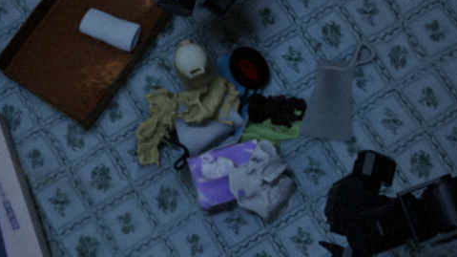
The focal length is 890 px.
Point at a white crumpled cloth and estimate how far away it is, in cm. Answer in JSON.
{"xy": [275, 193], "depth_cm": 159.8}
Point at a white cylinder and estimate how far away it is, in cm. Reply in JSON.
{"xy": [118, 37], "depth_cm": 171.3}
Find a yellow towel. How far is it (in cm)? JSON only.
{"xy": [150, 132], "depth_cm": 166.2}
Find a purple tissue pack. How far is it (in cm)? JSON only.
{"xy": [210, 192], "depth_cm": 160.8}
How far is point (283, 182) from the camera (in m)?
1.61
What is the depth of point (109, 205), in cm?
167.5
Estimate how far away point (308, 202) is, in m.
1.66
